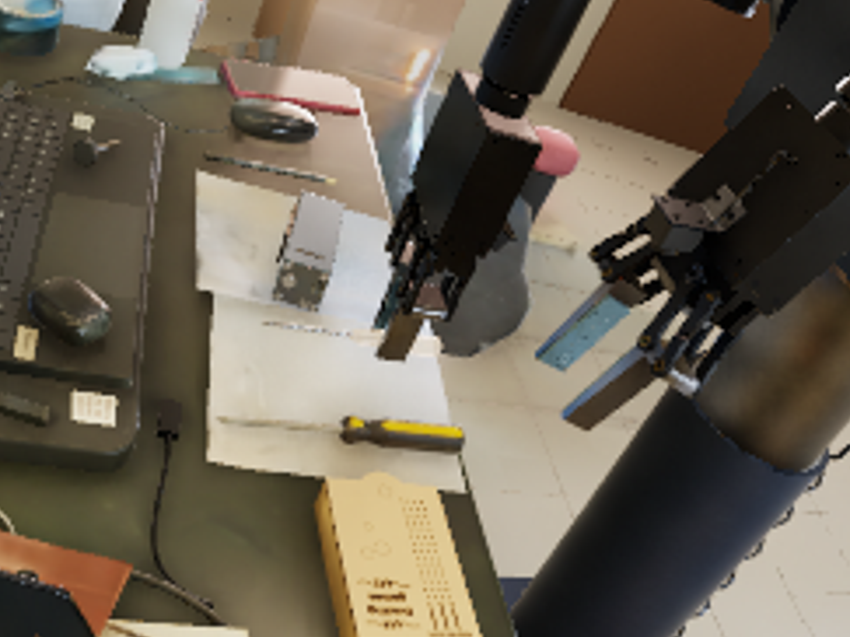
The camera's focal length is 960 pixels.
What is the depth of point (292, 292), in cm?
78.0
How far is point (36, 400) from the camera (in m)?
0.57
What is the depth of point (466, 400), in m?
2.07
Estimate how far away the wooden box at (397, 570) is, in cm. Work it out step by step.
Actual size ≈ 9.0 cm
Edge pixels: (329, 584), (458, 558)
Size in the image = sqrt((458 - 329)^2 + (584 - 558)^2) = 132 px
Distance = focal length * actual size / size in the image = 960 * 9.0 / 132 = 65.5 cm
